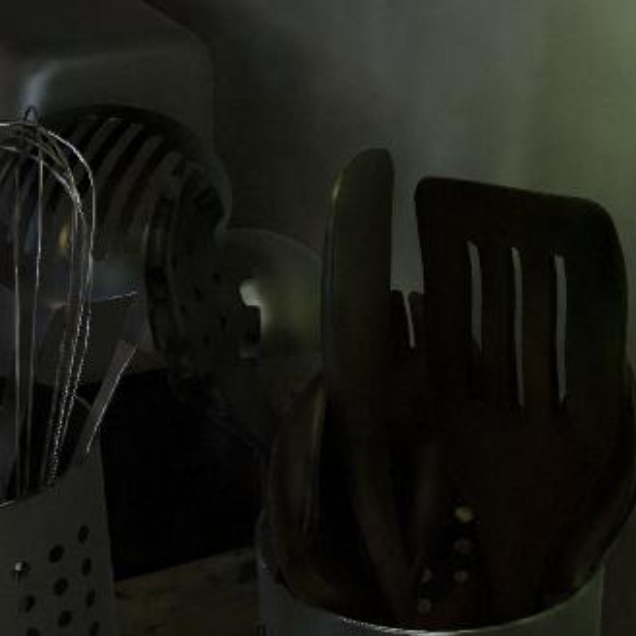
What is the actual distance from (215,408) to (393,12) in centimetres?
23.0

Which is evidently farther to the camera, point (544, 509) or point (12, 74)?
point (12, 74)

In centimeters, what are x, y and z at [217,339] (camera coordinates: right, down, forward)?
(-3.4, 0.7, 50.1)

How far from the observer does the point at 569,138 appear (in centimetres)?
53.1

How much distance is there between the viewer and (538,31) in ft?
1.762

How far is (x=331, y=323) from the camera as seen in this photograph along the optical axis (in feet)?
1.480

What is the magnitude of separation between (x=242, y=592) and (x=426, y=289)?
13.32 inches

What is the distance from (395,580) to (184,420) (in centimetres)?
30.4

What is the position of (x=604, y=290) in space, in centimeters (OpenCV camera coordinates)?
(8.8, -0.8, 45.3)

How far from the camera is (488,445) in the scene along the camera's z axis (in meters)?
0.493

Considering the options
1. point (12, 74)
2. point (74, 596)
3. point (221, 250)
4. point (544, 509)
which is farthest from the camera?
point (12, 74)

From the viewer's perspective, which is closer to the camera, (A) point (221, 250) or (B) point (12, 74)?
(A) point (221, 250)

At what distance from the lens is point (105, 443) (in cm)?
76.7

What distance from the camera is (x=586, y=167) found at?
524mm

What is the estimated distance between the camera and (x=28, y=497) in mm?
530

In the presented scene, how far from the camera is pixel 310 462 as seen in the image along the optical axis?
1.467 feet

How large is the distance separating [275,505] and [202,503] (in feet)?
1.154
